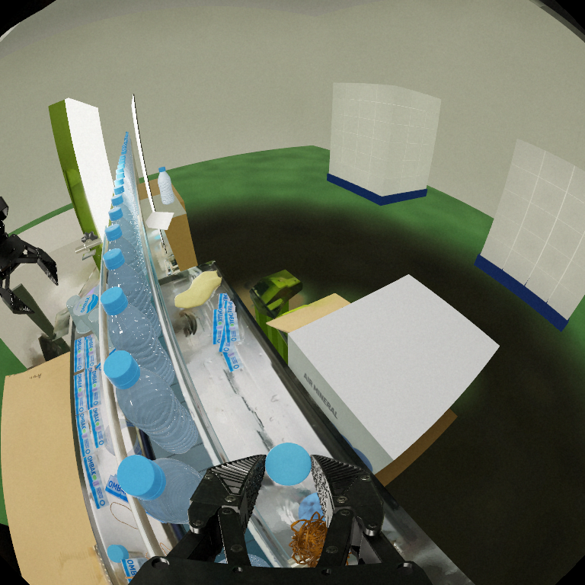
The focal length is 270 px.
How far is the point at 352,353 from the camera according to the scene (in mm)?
407

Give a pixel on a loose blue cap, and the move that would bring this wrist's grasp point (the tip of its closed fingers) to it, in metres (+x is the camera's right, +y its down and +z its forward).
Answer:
[290,465], offset (0.002, -0.004, -0.011)

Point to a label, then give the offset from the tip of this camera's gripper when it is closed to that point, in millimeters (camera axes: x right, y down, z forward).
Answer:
[99,499], offset (-323, 226, 107)

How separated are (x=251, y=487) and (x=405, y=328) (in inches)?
15.31

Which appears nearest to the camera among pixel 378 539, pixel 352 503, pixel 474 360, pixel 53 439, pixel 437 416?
pixel 378 539

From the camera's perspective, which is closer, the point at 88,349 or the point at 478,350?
the point at 478,350

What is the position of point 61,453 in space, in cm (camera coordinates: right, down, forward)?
(-56.9, 39.6, 40.7)

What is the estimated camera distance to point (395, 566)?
44mm

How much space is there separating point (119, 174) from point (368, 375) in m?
0.981

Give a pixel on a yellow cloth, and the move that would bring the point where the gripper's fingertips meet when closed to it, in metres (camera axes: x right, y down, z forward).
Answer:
(202, 285), offset (-0.229, -0.142, 0.504)

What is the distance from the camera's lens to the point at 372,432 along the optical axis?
1.011ft

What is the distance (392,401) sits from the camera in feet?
1.120

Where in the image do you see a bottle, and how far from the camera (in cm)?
(158,403), 23.2 cm

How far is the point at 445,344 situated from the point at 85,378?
0.733 m

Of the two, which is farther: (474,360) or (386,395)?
(474,360)

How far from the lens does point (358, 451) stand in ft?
1.177

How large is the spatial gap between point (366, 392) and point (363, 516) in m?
0.282

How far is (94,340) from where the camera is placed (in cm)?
54.0

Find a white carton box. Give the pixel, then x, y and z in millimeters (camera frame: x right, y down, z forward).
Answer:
[392,358], at (157, 104, 397)

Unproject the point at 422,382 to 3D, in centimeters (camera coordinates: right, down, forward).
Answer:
(19.6, 13.6, 36.0)

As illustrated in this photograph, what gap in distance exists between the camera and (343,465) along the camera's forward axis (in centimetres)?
14.0

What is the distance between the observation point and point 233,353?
1.761 feet
